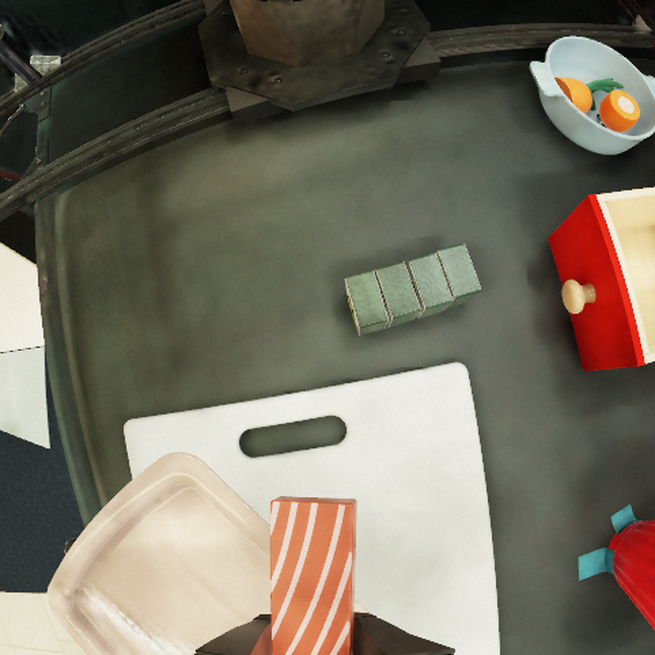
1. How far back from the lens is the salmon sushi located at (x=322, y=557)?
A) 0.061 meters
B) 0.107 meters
B) 0.107 meters
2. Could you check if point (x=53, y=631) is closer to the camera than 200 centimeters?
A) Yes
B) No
A) Yes
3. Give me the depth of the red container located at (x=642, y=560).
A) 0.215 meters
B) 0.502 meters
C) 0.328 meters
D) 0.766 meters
A) 0.215 meters
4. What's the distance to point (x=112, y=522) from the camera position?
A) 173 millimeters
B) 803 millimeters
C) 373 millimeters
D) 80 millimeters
A) 173 millimeters
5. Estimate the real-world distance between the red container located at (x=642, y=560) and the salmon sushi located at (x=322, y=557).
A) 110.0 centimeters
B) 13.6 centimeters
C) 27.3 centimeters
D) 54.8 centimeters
C) 27.3 centimeters
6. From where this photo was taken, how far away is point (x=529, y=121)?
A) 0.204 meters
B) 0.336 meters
B) 0.336 meters
